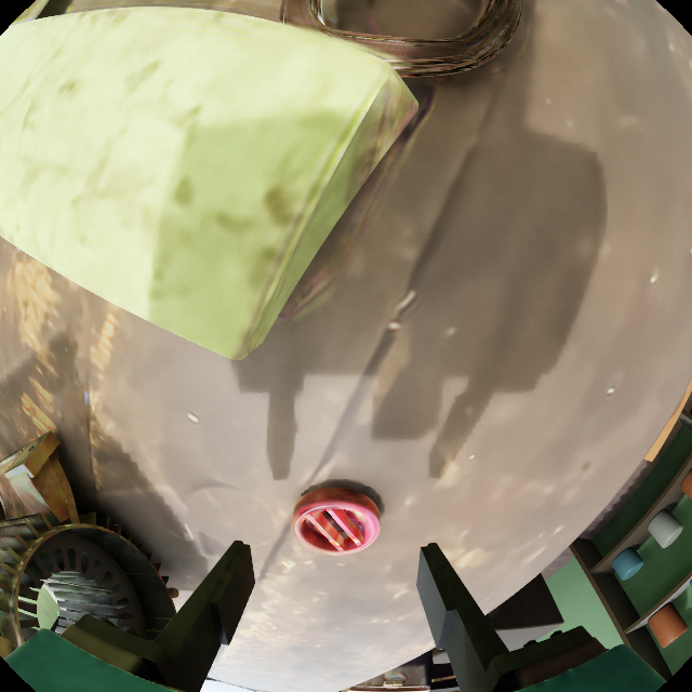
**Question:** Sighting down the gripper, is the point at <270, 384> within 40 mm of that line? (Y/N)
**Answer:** N

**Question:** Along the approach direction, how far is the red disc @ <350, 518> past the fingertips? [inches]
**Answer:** 1.8 in

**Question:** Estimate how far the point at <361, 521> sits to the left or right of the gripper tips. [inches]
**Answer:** right by 0.5 in

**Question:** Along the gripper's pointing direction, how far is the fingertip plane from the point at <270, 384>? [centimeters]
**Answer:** 2.0 cm

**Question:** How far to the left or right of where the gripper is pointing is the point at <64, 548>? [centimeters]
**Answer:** left by 19.5 cm

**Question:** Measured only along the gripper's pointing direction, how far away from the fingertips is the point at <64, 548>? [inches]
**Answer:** 0.9 in

